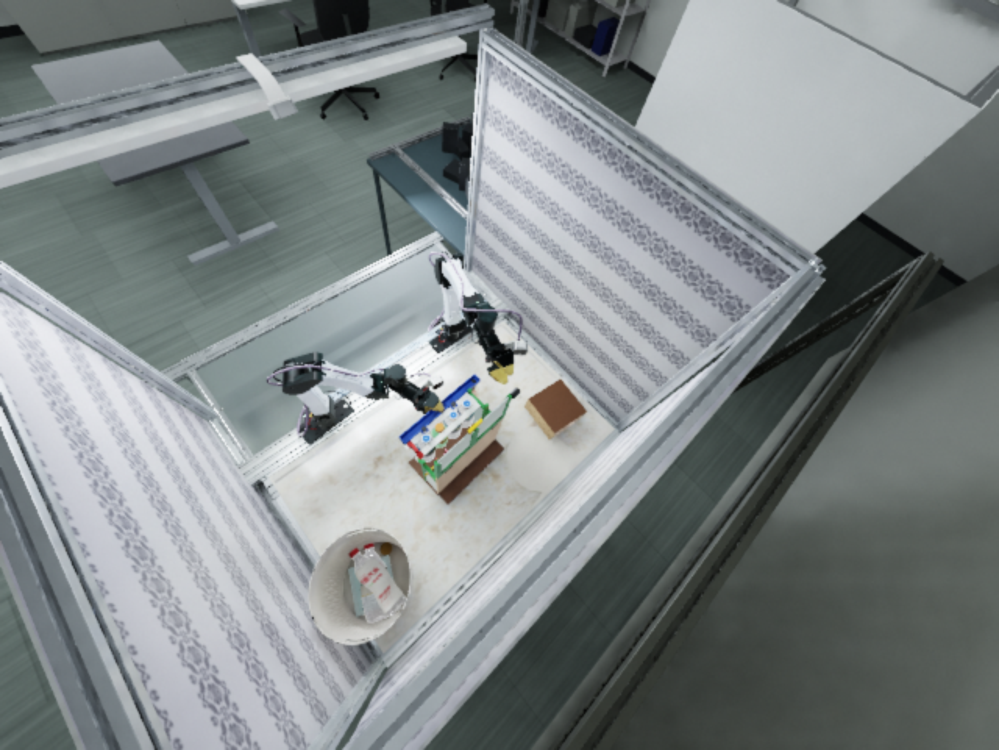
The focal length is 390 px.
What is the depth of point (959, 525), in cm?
101.4
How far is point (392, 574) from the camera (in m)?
1.26
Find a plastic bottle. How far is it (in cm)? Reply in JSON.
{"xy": [364, 564], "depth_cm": 118.7}
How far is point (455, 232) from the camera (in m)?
2.04
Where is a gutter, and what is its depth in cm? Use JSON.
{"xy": [472, 382], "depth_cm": 137.0}
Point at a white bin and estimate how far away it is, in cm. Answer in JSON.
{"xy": [336, 617], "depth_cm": 107.1}
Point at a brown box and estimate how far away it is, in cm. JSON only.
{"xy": [564, 411], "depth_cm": 151.5}
